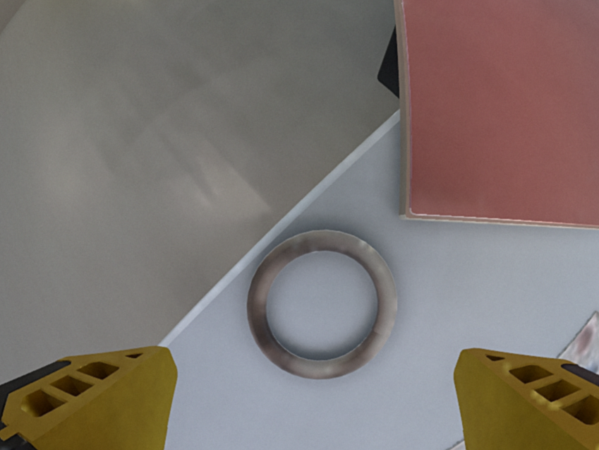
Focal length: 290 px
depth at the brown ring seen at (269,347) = 128 millimeters
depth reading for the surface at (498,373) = 56 millimeters
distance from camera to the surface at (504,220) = 116 millimeters
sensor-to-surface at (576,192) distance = 111 millimeters
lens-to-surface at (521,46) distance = 114 millimeters
